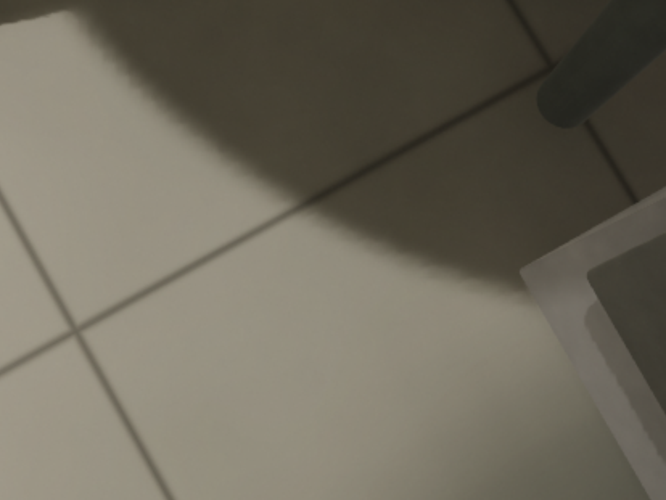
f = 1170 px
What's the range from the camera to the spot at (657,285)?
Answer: About 687 mm from the camera.
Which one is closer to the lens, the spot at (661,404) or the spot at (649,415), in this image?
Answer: The spot at (661,404) is nearer.
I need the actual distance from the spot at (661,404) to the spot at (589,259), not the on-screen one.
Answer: Estimated: 143 mm.
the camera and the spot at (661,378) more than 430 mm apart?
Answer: Yes.
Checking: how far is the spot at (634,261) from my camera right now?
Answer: It's 696 mm away.
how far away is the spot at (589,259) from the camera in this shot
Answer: Maybe 853 mm.
